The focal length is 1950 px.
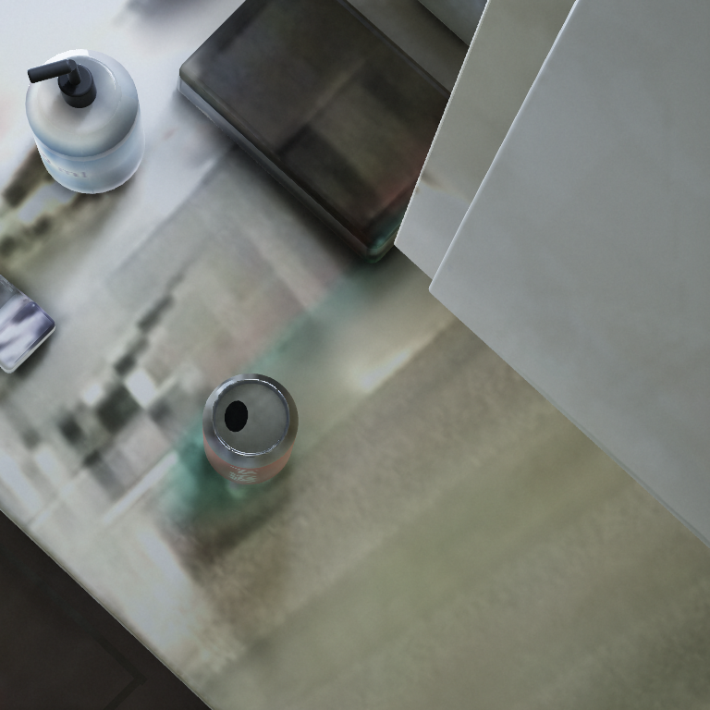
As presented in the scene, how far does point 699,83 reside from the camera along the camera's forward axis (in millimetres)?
618

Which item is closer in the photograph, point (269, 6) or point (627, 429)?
point (627, 429)

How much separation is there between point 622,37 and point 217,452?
2.419 feet

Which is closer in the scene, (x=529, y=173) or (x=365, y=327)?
(x=529, y=173)

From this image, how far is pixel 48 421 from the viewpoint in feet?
4.680

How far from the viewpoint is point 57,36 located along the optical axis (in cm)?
148.6

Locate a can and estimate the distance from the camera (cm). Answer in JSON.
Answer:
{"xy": [257, 414], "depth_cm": 132.8}

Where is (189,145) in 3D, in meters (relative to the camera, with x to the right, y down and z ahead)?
(-0.126, -0.159, 1.478)

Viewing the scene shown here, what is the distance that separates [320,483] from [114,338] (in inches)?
7.36

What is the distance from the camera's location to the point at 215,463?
4.544 ft

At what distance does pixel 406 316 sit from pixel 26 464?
0.302 meters

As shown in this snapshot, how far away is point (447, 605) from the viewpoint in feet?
4.663

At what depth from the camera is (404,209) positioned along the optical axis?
1.429 meters

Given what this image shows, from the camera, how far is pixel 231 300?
1.456 metres

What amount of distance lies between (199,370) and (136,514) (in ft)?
0.382

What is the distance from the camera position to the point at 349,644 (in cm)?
141.0

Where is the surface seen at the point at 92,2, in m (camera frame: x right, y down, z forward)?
(-0.201, -0.271, 1.494)

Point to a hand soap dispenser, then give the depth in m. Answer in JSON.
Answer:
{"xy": [94, 143], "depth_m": 1.359}

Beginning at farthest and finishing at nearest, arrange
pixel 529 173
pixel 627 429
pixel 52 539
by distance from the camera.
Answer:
pixel 52 539 > pixel 627 429 > pixel 529 173
